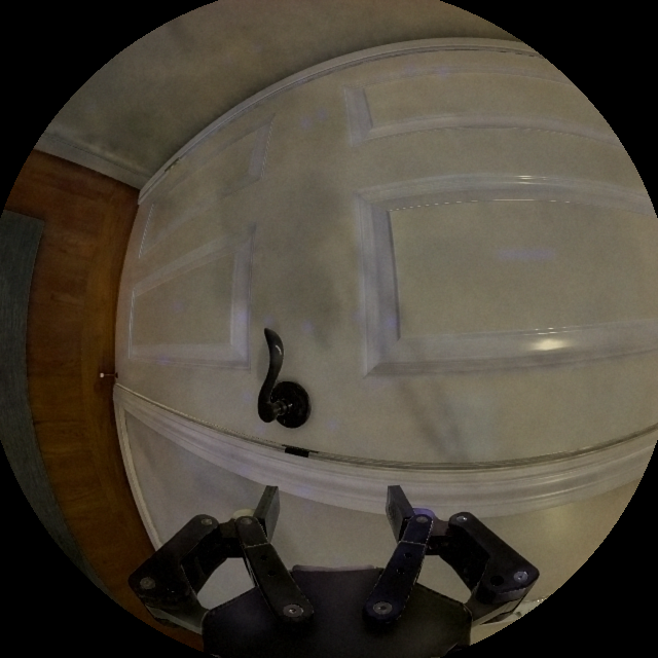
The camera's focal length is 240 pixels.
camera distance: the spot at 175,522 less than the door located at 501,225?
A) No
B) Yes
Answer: A
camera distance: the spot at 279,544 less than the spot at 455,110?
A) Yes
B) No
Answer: B
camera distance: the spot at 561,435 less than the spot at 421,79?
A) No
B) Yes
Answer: B
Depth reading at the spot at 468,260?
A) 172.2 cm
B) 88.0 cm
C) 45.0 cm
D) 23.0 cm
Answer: D
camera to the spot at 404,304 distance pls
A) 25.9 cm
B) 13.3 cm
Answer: A
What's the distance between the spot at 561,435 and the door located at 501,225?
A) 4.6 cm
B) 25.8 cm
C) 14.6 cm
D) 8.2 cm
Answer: B
